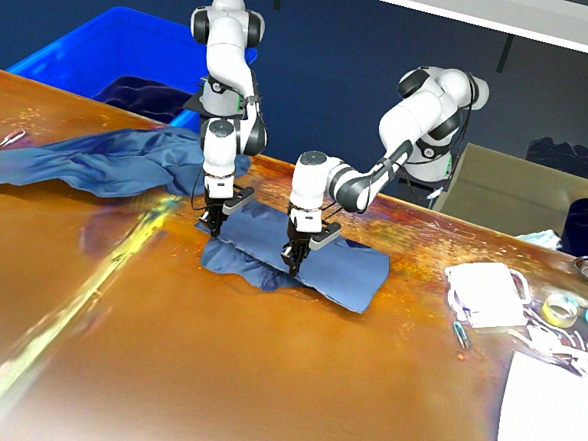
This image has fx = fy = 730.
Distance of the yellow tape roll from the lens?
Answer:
2.09 m
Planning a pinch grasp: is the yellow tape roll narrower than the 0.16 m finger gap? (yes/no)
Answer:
yes
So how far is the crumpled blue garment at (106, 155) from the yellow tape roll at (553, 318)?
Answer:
1.45 m
